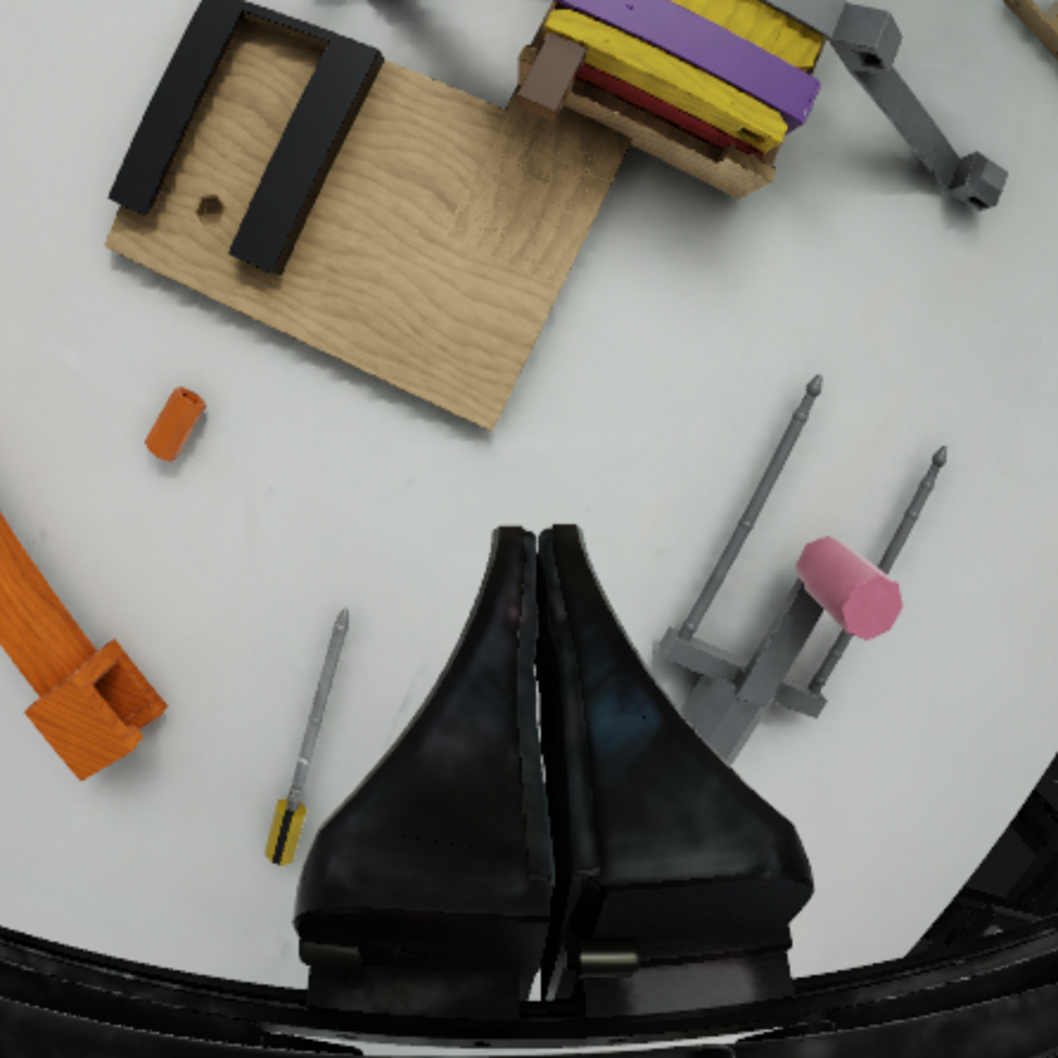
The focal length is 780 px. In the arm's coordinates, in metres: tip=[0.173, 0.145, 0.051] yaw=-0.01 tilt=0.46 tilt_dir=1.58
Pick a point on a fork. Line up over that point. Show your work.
Fork: at (750, 684)
Going straight down, the gripper lands at: (527, 447)
Offset right in the picture ≈ 0.072 m
Offset up in the picture ≈ -0.073 m
Picture right, in the arm's axes = (cos(yaw), sin(yaw)) = (cos(-0.01), sin(-0.01)) = (1.000, -0.010)
Picture up, in the arm's axes = (-sin(yaw), cos(yaw)) = (0.010, 1.000)
Move = offset right × picture right + offset up × picture up = 0.072 × (1.000, -0.010) + (-0.073) × (0.010, 1.000) = (0.071, -0.074) m
New position = tip + move = (0.173, 0.145) + (0.071, -0.074) = (0.244, 0.071) m
Distance to move = √(0.071² + (-0.074)²) = 0.103 m
Lined up before the move (within 0.02 m)? 0.103 ≥ 0.02, so no
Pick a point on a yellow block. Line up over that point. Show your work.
Yellow block: at (741, 117)
Going straight down, the gripper lands at: (527, 447)
Offset right in the picture ≈ 0.055 m
Offset up in the picture ≈ 0.095 m
Picture right, in the arm's axes = (cos(yaw), sin(yaw)) = (cos(-0.01), sin(-0.01)) = (1.000, -0.010)
Picture up, in the arm's axes = (-sin(yaw), cos(yaw)) = (0.010, 1.000)
Move = offset right × picture right + offset up × picture up = 0.055 × (1.000, -0.010) + 0.095 × (0.010, 1.000) = (0.056, 0.094) m
New position = tip + move = (0.173, 0.145) + (0.056, 0.094) = (0.229, 0.239) m
Distance to move = √(0.056² + 0.094²) = 0.109 m
Lined up before the move (within 0.02 m)? 0.109 ≥ 0.02, so no
